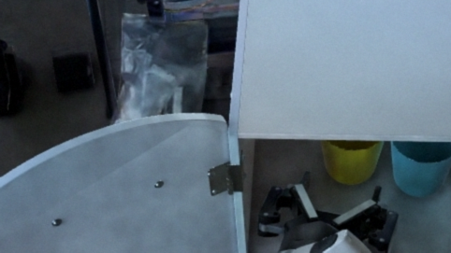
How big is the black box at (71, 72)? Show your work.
Real size ≈ 11.5 cm
Endpoints: (54, 75), (91, 69)
Size in the image = √((91 - 54)² + (75 - 69)²) = 37 px
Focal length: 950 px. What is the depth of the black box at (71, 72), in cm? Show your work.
Depth = focal length × real size / size in the image = 950 × 11.5 / 37 = 295.3 cm
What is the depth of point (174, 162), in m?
0.88
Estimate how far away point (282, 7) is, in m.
0.99
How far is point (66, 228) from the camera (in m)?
0.88
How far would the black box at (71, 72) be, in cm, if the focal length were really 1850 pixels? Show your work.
Depth = focal length × real size / size in the image = 1850 × 11.5 / 37 = 575.0 cm
